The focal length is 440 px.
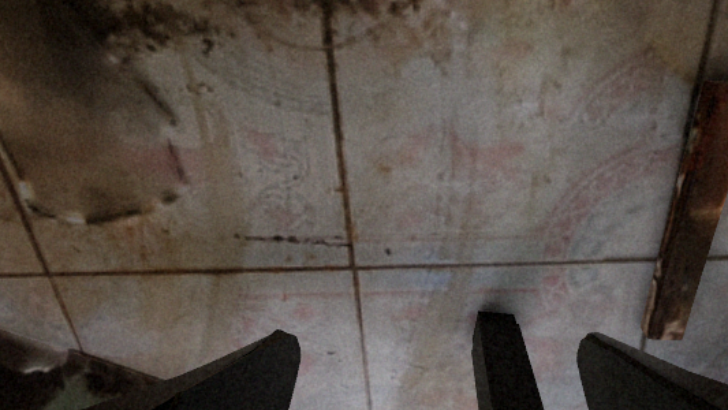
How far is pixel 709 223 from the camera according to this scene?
335 millimetres

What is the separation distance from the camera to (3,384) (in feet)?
1.567

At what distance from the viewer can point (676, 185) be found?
346 millimetres

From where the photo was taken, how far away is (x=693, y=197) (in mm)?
329

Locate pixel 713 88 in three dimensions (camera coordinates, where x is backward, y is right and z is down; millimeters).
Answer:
(-298, 282, -93)

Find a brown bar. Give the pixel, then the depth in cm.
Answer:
[671, 269], 35.8 cm

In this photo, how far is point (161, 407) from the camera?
0.076 meters

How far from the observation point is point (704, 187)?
0.325 m

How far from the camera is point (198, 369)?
9.5cm

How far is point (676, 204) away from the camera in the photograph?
0.345 metres
